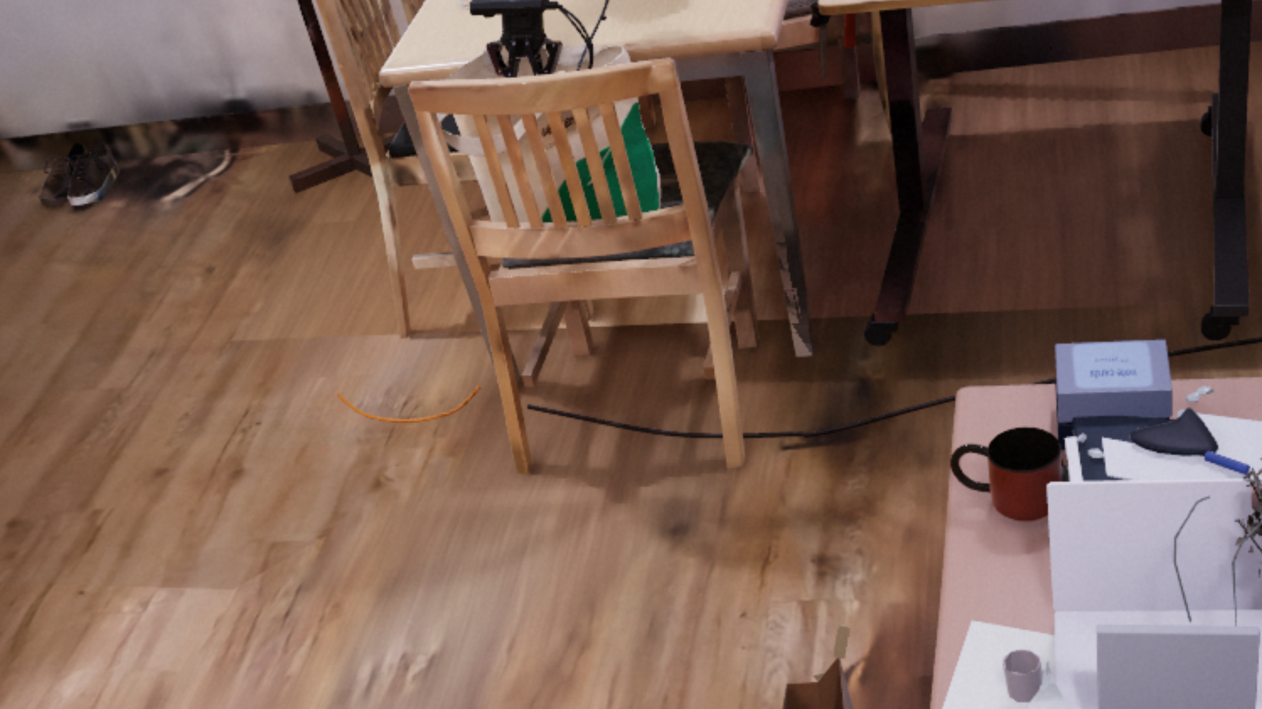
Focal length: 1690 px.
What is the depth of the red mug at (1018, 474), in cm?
240.7
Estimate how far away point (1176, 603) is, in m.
2.13
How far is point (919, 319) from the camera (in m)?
3.57
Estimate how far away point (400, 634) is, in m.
3.11
